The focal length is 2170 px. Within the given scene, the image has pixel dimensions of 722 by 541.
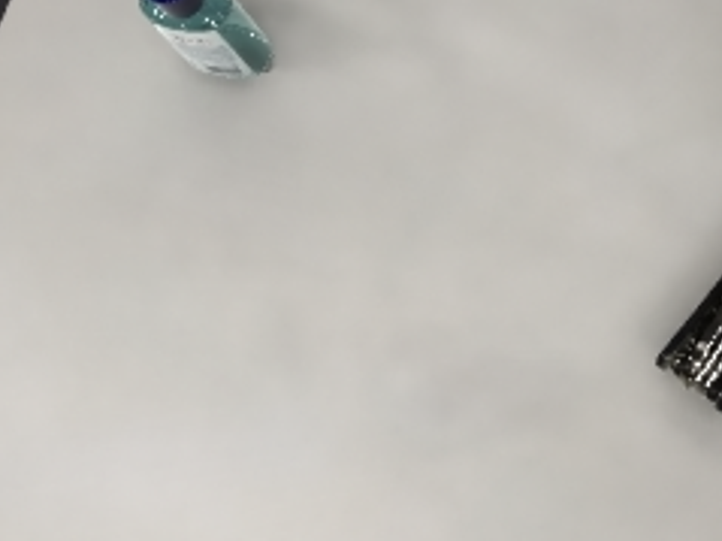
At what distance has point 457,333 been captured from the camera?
114.5 cm

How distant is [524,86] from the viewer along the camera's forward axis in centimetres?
116.6

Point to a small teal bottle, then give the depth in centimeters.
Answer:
(212,46), 114.8 centimeters

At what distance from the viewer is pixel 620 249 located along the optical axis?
1.135 meters

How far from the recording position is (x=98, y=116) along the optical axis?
3.991 feet

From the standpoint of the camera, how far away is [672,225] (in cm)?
113.1

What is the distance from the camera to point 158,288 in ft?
3.894

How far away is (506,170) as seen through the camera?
3.799 ft
